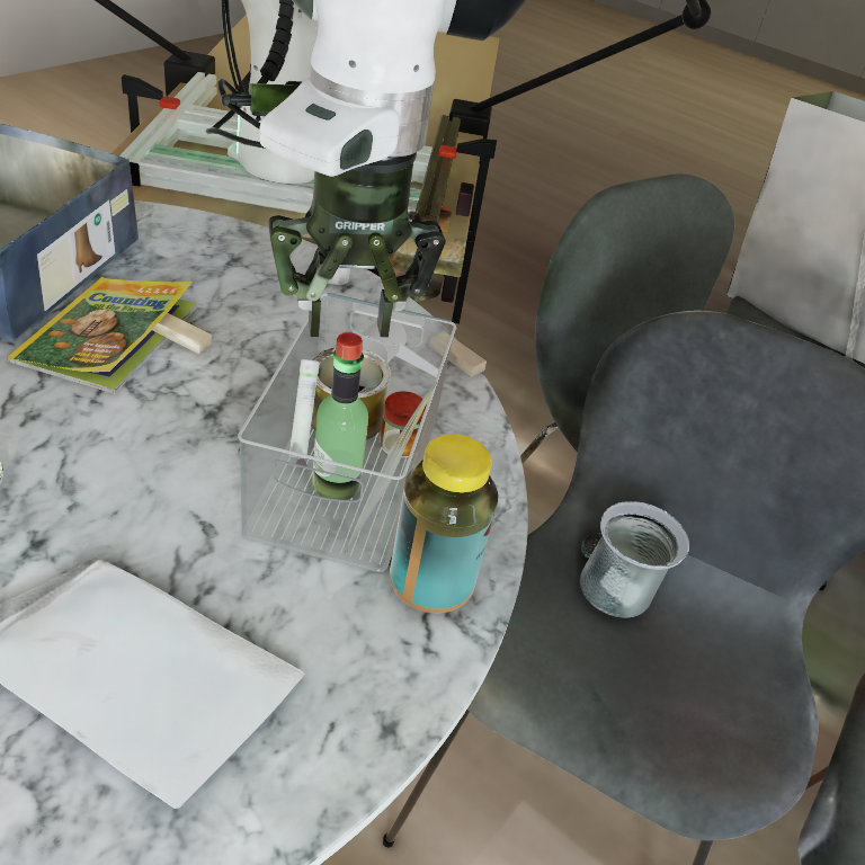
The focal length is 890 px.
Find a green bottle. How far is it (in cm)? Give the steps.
Pixel: (348, 448)
Opposite edges: (318, 406), (367, 410)
Apparent span = √((367 − 318)² + (410 − 406)²) = 49 px
Real span ≈ 4.5 cm
Distance from the camera = focal length × real span / apparent span = 890 × 4.5 / 49 = 81.7 cm
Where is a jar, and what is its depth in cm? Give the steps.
Pixel: (440, 570)
Opposite edges: (396, 529), (484, 549)
Apparent span = √((484 − 396)² + (549 − 529)²) = 90 px
Real span ≈ 7.8 cm
Distance from the camera = focal length × real span / apparent span = 890 × 7.8 / 90 = 77.1 cm
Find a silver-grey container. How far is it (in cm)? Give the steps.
Pixel: (612, 585)
Opposite edges: (592, 605), (662, 510)
Apparent span = √((662 − 592)² + (605 − 510)²) = 118 px
Real span ≈ 16.1 cm
Distance from the camera = focal length × real span / apparent span = 890 × 16.1 / 118 = 121.4 cm
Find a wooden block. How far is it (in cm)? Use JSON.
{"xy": [471, 362], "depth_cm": 107.8}
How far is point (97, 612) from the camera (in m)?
0.736
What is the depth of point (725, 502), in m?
1.262
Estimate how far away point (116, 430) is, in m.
0.926
